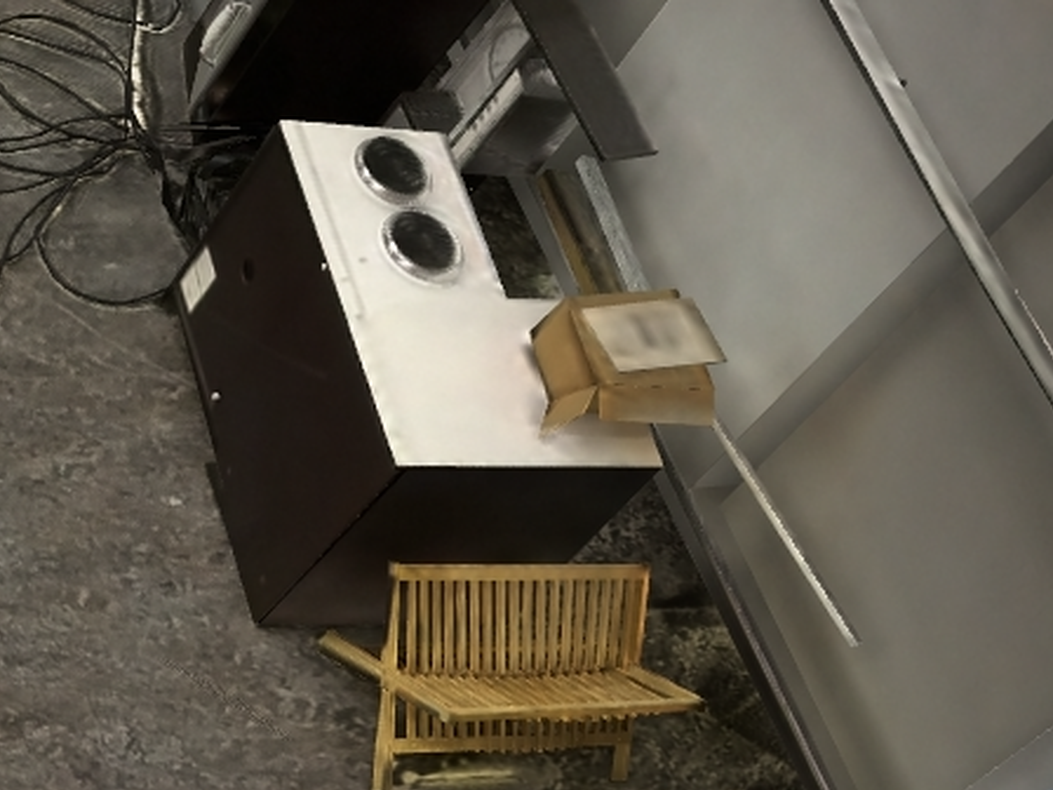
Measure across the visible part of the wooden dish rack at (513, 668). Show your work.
True size ≈ 28.3 cm
Edge pixels: (505, 564), (516, 751)
Size in pixels = √((516 − 505)² + (751 − 564)²) = 187 px
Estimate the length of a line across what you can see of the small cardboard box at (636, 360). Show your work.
True size ≈ 27.0 cm
Edge pixels: (538, 367), (723, 354)
Size in pixels = √((723 − 538)² + (367 − 354)²) = 185 px
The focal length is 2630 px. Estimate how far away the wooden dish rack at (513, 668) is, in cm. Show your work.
Depth = focal length × true size ÷ size in pixels = 2630 × 28.3 ÷ 187 = 398.0 cm
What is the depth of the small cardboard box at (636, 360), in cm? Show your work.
Depth = focal length × true size ÷ size in pixels = 2630 × 27.0 ÷ 185 = 383.8 cm
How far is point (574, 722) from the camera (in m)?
3.98
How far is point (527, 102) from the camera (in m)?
4.01
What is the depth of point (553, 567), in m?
3.93
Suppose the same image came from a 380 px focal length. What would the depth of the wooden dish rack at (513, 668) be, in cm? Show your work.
Depth = focal length × true size ÷ size in pixels = 380 × 28.3 ÷ 187 = 57.5 cm
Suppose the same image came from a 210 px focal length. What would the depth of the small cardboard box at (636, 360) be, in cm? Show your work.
Depth = focal length × true size ÷ size in pixels = 210 × 27.0 ÷ 185 = 30.6 cm
